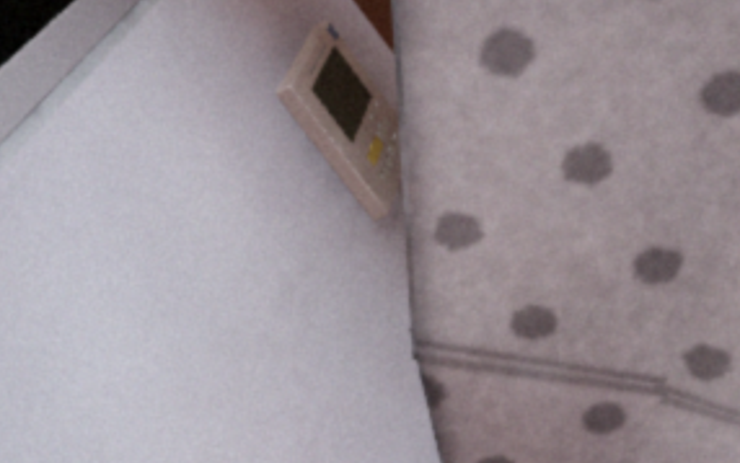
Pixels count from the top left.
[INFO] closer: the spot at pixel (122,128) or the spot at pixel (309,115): the spot at pixel (122,128)
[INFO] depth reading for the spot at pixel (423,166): 19cm
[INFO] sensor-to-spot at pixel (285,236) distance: 72cm
